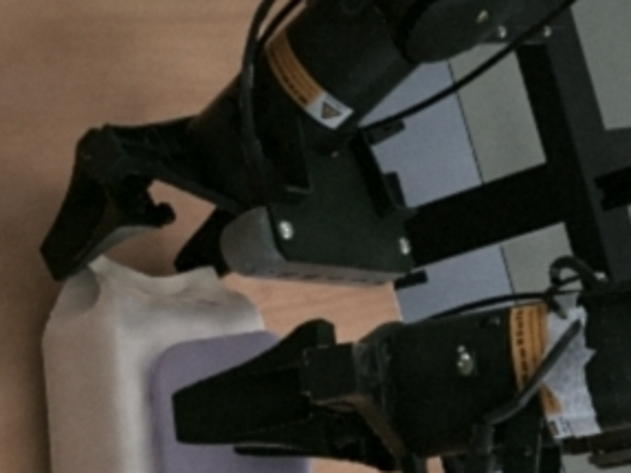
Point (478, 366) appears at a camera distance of twenty-four inches.
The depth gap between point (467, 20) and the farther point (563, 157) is twenty-three inches.
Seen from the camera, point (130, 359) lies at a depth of twenty-nine inches.
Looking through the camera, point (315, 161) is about twenty-nine inches away.
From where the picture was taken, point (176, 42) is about thirty-six inches away.
